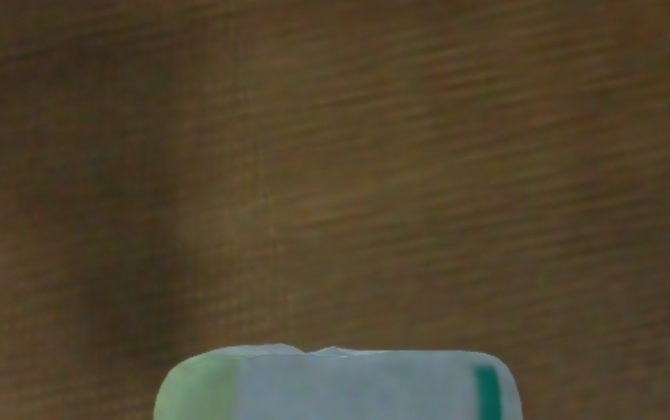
<question>What depth would a depth sensor at the camera report for the spot at (x=465, y=100)?</question>
<answer>Approximately 0.224 m.</answer>
<question>Guess how far the spot at (x=79, y=79) is from the lens.</question>
<answer>Approximately 0.228 m.</answer>
<question>What is the depth value of the spot at (x=56, y=356)?</question>
<answer>Approximately 0.214 m.</answer>
<question>For the log: distance between the spot at (x=590, y=341) and the spot at (x=662, y=383)?</question>
<answer>Approximately 0.016 m.</answer>
